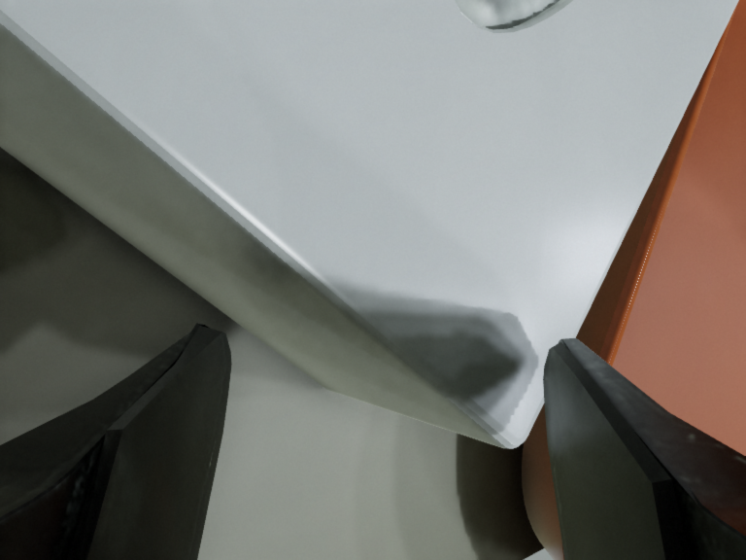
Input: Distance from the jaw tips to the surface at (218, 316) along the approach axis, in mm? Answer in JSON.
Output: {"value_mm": 22}
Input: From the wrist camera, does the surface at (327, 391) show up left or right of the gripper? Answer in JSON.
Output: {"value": "left"}
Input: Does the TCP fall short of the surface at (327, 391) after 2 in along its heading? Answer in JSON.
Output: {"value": false}
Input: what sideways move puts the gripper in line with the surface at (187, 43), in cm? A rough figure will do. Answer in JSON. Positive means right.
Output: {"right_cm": -3}
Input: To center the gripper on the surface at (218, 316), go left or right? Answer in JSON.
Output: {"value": "left"}
